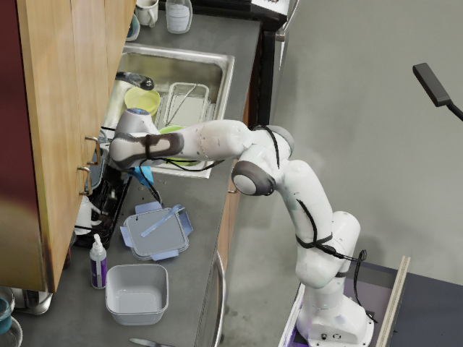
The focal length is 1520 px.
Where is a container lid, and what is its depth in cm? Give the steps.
Location: (174, 226)
Edge pixels: (123, 238), (190, 223)
Apparent size = √((190 − 123)² + (238 − 223)²) = 69 px
Real size ≈ 20.6 cm
Depth = focal length × real size / apparent size = 1520 × 20.6 / 69 = 453.8 cm
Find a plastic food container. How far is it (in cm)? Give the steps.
Location: (124, 296)
Edge pixels: (105, 294), (168, 294)
Apparent size = 168 − 105 = 63 px
Real size ≈ 17.7 cm
Depth = focal length × real size / apparent size = 1520 × 17.7 / 63 = 427.0 cm
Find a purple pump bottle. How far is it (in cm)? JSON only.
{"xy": [100, 264], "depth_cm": 430.8}
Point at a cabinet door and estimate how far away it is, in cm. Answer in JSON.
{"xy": [55, 120], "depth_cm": 347.3}
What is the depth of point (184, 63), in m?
5.056
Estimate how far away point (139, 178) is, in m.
4.350
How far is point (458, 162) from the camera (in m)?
5.936
